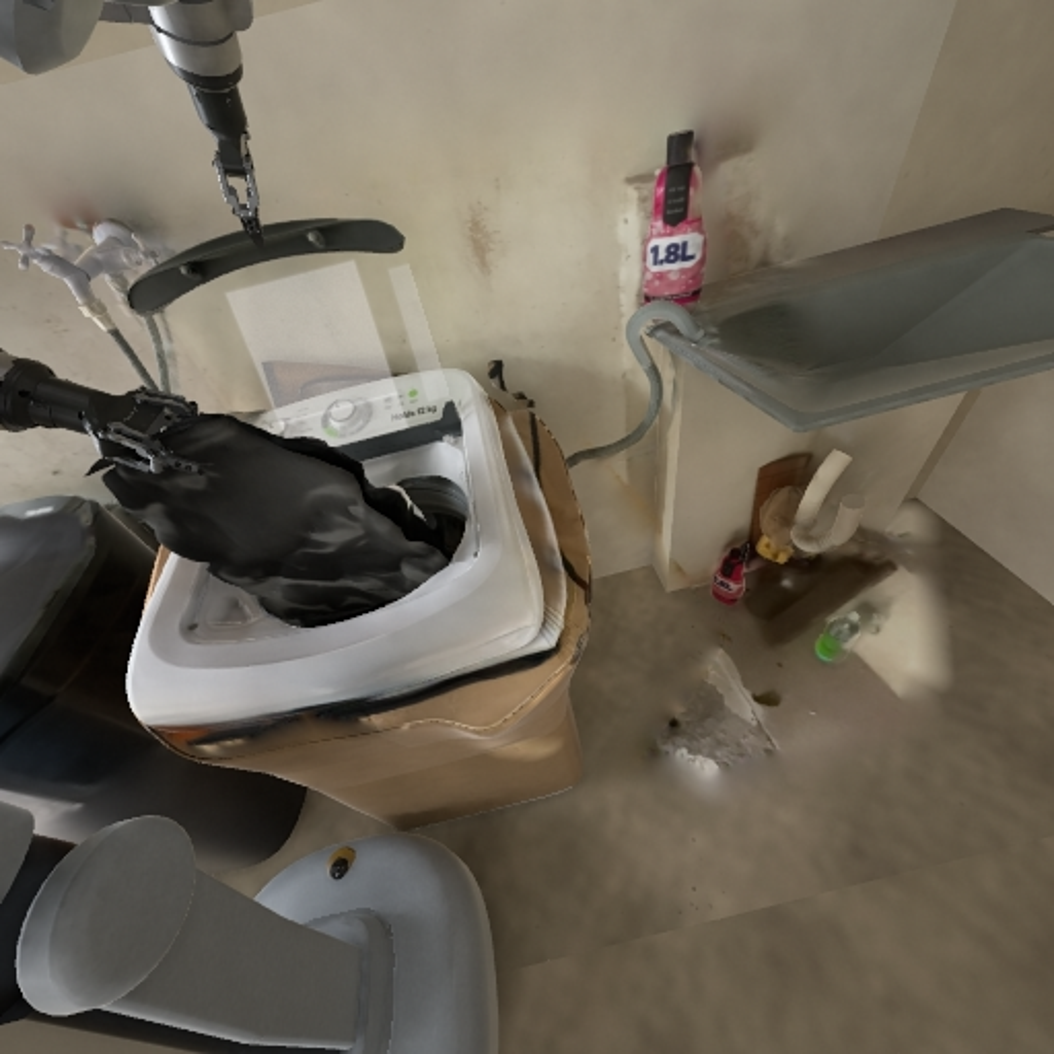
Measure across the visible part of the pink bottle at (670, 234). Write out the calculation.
True span ≈ 10.8 cm
Edges: (648, 232), (707, 239)
Span in the image = sqrt((707 - 648)^2 + (239 - 232)^2) = 59 px
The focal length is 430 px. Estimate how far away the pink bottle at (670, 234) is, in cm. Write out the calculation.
Depth = focal length * true span / span in the image = 430 * 10.8 / 59 = 78.7 cm
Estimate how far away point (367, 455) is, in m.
0.851
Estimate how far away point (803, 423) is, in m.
0.590
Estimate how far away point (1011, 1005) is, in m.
0.818
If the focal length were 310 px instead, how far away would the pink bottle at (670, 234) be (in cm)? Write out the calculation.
Depth = focal length * true span / span in the image = 310 * 10.8 / 59 = 56.7 cm
